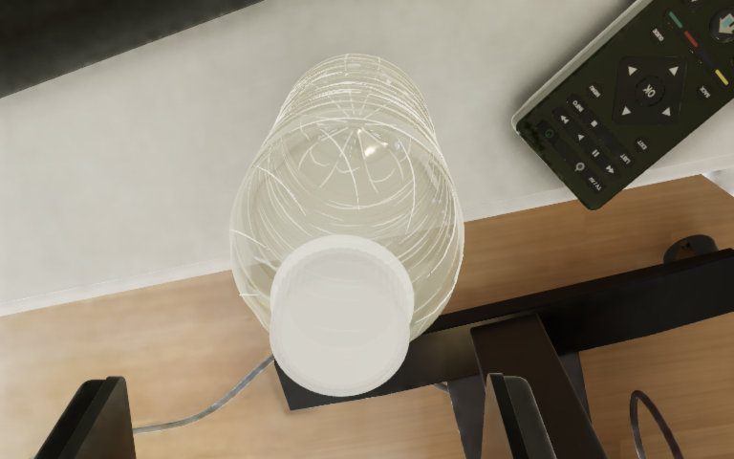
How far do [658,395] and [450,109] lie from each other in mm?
955

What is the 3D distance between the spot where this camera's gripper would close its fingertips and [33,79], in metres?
0.209

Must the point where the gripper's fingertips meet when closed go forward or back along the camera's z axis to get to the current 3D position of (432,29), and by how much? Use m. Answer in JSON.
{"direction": "forward", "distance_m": 0.183}

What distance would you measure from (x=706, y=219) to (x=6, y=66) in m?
0.978

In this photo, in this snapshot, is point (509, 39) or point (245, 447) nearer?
point (509, 39)

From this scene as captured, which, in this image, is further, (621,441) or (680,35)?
(621,441)

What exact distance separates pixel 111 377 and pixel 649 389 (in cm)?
113.6

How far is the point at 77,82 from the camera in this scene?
0.322 m

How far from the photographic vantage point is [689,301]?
37.15 inches

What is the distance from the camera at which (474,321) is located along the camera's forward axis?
3.108ft

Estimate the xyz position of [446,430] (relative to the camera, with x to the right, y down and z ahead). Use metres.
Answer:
(0.126, 0.318, 1.152)

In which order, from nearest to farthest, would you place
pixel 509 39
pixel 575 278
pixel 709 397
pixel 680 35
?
1. pixel 680 35
2. pixel 509 39
3. pixel 575 278
4. pixel 709 397

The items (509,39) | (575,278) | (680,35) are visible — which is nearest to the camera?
(680,35)

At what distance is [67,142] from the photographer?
332 millimetres

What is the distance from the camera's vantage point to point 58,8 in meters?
0.239

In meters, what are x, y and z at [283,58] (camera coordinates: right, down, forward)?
(-0.036, -0.074, 0.318)

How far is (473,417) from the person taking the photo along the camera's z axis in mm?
995

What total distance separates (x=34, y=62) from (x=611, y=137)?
0.745 feet

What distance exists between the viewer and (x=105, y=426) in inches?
4.43

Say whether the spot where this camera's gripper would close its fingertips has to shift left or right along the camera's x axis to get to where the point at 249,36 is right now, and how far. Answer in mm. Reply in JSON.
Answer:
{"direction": "left", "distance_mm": 41}

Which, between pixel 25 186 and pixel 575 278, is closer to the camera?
pixel 25 186

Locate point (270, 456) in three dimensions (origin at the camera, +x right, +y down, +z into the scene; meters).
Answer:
(-0.154, 0.364, 1.169)

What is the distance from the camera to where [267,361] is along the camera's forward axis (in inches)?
43.04

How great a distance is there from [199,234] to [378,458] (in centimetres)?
90.5

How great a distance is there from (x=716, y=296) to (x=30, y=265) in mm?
857

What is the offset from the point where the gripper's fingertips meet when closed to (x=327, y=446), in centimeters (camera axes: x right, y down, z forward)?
(-5.3, 31.4, 103.3)

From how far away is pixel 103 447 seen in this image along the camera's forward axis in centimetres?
11.2
